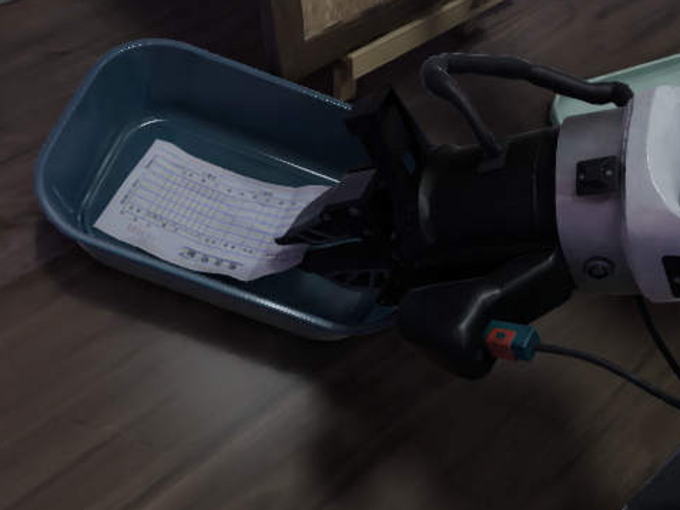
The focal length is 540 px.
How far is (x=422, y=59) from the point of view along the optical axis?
0.52 metres

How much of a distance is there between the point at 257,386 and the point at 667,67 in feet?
1.71

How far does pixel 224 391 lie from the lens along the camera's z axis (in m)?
0.35

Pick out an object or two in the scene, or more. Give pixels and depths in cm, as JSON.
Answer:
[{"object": "pale receipt", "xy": [190, 195], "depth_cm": 39.2}]

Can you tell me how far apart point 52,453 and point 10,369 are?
0.198 ft

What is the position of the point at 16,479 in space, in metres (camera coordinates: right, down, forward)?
(-0.194, 0.134, 0.294)

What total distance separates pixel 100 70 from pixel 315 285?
0.675ft

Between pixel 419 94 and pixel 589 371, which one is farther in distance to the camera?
pixel 419 94

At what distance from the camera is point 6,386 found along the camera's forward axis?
12.33 inches

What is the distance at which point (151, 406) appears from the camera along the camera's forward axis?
33.1 centimetres

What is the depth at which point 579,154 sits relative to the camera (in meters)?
0.20

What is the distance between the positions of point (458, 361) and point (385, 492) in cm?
18.7

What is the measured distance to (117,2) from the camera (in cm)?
45.7

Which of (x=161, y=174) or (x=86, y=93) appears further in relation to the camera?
(x=161, y=174)

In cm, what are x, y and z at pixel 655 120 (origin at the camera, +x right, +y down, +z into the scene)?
(10.5, -4.5, 19.6)

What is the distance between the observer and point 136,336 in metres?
0.35

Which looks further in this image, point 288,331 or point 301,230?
point 288,331

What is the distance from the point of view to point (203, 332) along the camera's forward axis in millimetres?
360
